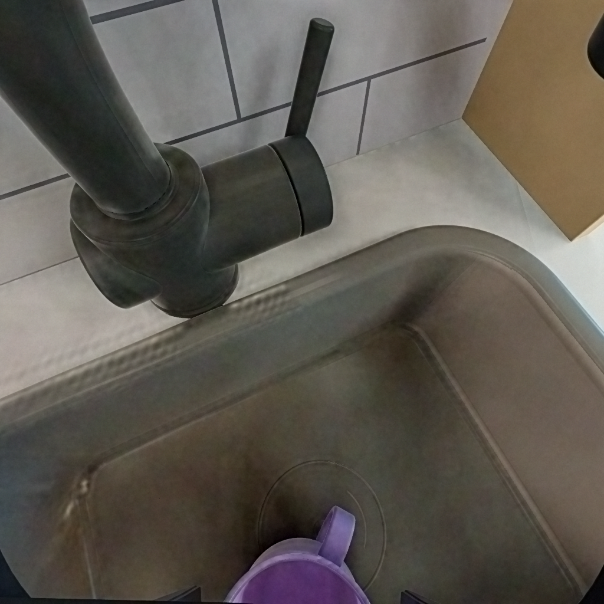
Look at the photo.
Should the end effector go left or right so it's aligned with the point at <429, 463>? Answer: Right
is the gripper right of the point at <425, 448> Answer: No
How far is the point at <183, 551> in front of your fingers, counting only the direction they point (centimetres)? Answer: 2.6 centimetres
